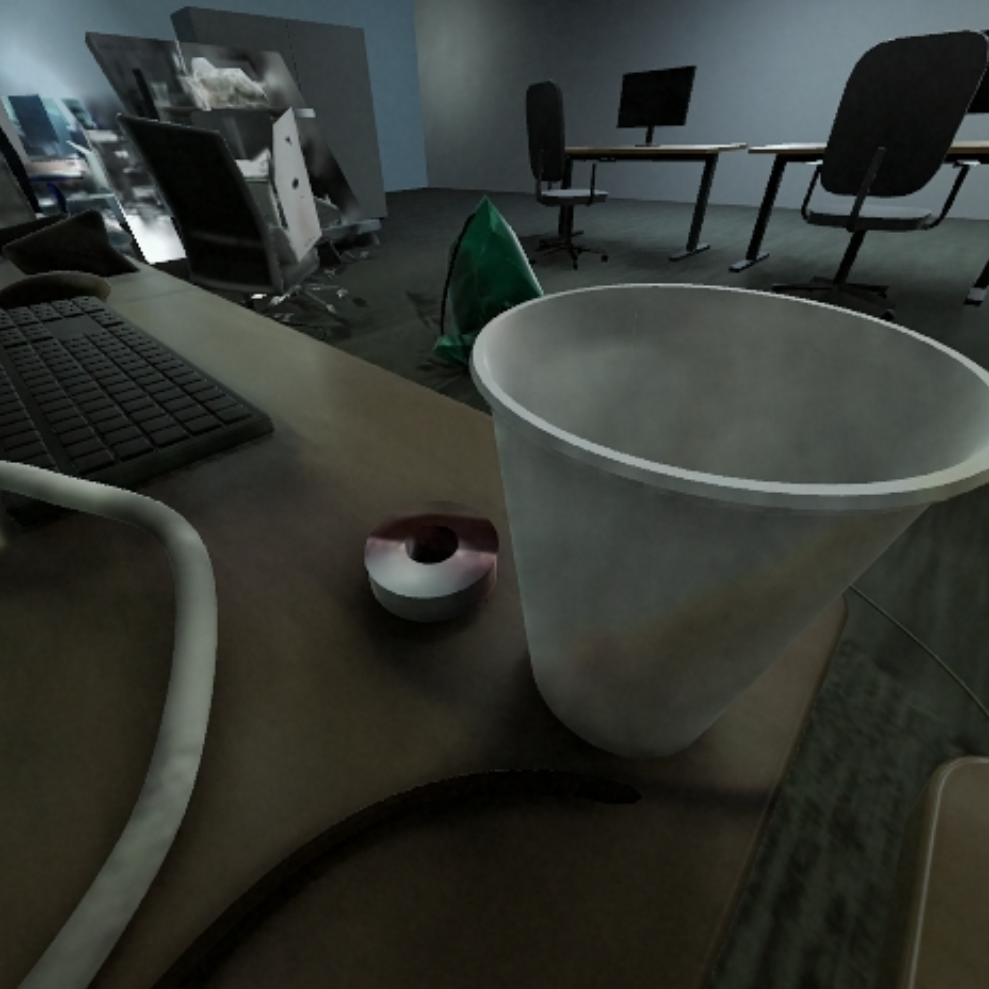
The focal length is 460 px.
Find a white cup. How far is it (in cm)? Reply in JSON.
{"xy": [700, 459], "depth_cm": 13.6}
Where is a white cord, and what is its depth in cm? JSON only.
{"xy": [158, 800], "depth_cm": 11.5}
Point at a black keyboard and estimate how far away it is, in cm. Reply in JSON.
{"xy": [52, 371], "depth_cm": 34.5}
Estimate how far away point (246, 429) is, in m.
0.274
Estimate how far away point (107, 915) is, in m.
0.101
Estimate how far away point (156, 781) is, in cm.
11.7
